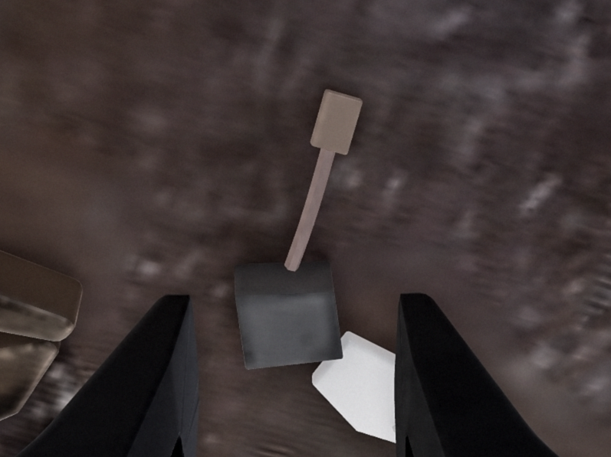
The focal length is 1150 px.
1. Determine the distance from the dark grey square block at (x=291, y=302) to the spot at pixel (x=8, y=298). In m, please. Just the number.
0.030
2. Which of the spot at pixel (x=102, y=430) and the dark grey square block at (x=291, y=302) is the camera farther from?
dark grey square block at (x=291, y=302)
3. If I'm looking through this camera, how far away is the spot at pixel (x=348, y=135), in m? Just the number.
0.120
